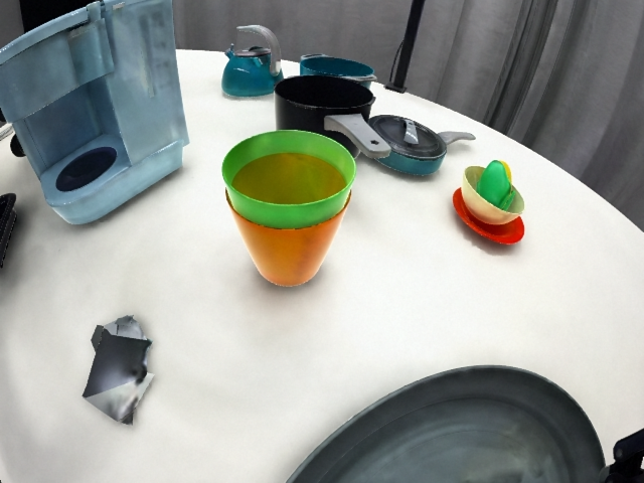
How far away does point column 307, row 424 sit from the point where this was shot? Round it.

0.15 metres

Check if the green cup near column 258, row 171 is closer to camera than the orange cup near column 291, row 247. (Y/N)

N

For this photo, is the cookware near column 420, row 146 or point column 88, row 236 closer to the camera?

point column 88, row 236

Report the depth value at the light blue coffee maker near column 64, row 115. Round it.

0.22 metres

